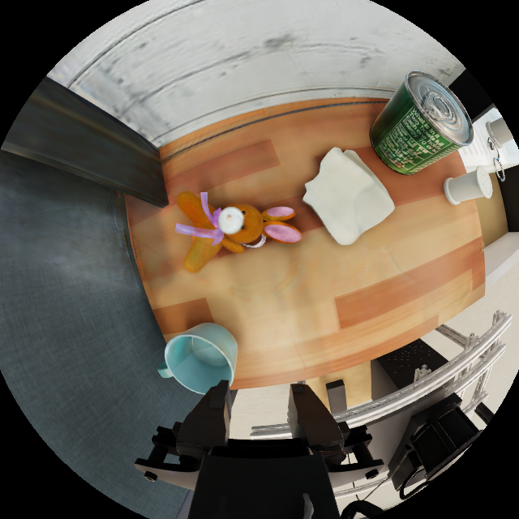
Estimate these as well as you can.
Input: In the gripper's frame, what's the up/down move from the current aim to the white pepper shaker? Give it in centimeters.
Output: Up by 14.7 cm.
Input: In the gripper's frame, what's the up/down move from the current aim to the green can @ (396, 137)? Give it in centimeters.
Output: Up by 17.3 cm.
Input: In the gripper's frame, what's the up/down move from the current aim to pixel (370, 220)? Give it in centimeters.
Output: Up by 11.0 cm.
Input: In the gripper's frame, what's the up/down move from the current aim to the orange plush bunny? Give it in centimeters.
Output: Up by 9.9 cm.
